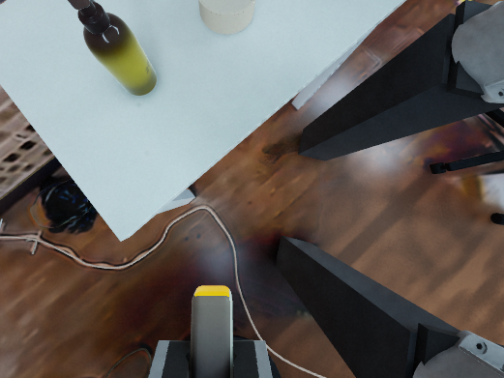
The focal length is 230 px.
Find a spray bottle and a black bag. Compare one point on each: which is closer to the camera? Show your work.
Spray bottle: pixel (109, 35), depth ≈ 26.7 cm
Black bag: pixel (47, 203), depth ≈ 103.3 cm
Depths: 26.7 < 103.3
Closer: spray bottle
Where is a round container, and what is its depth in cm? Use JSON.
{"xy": [226, 3], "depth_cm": 41.8}
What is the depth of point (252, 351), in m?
0.094
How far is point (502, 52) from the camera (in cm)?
33.9
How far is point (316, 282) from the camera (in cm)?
65.2
